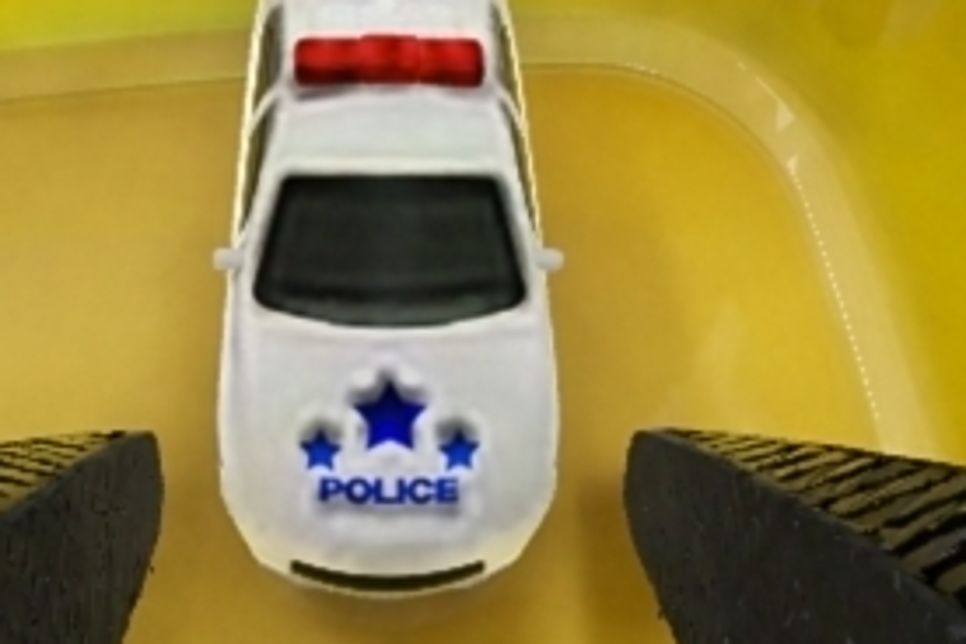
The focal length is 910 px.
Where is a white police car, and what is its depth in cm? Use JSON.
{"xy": [334, 481], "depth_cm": 10.0}
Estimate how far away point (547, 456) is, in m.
0.102
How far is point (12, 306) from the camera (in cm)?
13.7
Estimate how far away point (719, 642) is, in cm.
6.9
